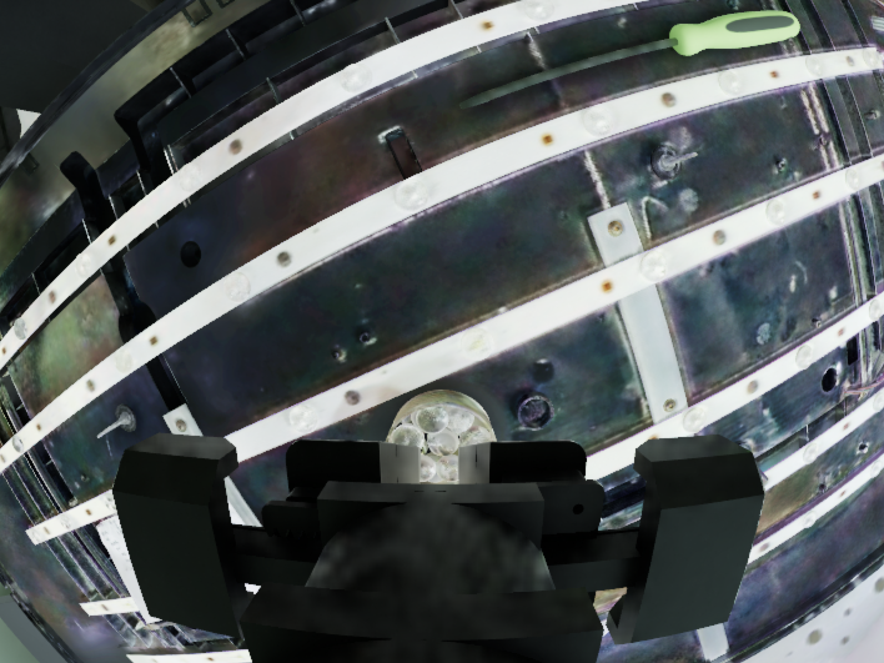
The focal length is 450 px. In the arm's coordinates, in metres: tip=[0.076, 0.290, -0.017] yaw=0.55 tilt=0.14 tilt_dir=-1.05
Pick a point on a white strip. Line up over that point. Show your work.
White strip: at (245, 146)
Where the gripper would land: (440, 437)
Error right in the image: about -0.096 m
Error up in the image: about 0.146 m
Image right, in the arm's axes = (cos(yaw), sin(yaw)) = (cos(0.55), sin(0.55)) = (0.853, 0.523)
Image up, in the arm's axes = (-sin(yaw), cos(yaw)) = (-0.523, 0.853)
Move = error right * image right + error up * image up = -0.096 * (0.853, 0.523) + 0.146 * (-0.523, 0.853) = (-0.158, 0.074) m
Goal = tip + move = (0.076, 0.290) + (-0.158, 0.074) = (-0.082, 0.364) m
Distance to move = sqrt((-0.158)^2 + 0.074^2) = 0.174 m
Lined up before the move (within 0.02 m)? 0.174 >= 0.02, so no
